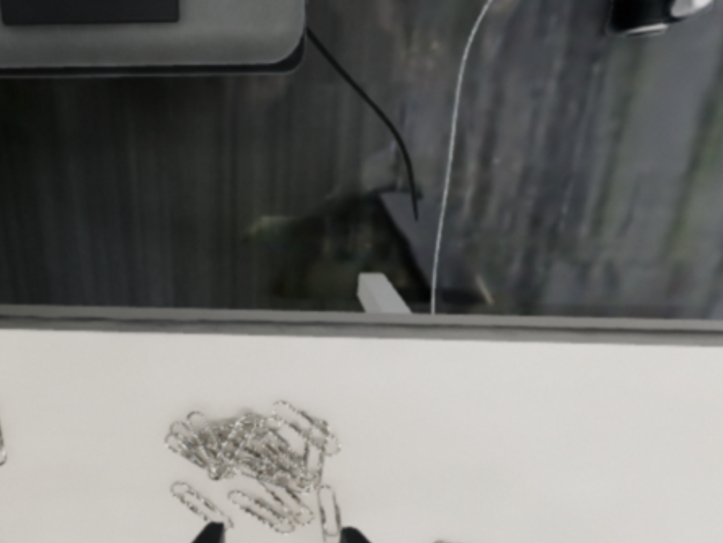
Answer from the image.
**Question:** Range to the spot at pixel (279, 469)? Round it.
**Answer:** It's 7 in away.

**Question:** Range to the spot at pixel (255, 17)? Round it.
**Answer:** It's 25 in away.

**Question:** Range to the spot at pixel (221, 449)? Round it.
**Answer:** It's 7 in away.

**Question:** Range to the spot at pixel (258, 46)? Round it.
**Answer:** It's 26 in away.

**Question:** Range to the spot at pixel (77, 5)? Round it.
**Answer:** It's 24 in away.

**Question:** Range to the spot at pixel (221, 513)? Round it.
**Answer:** It's 7 in away.

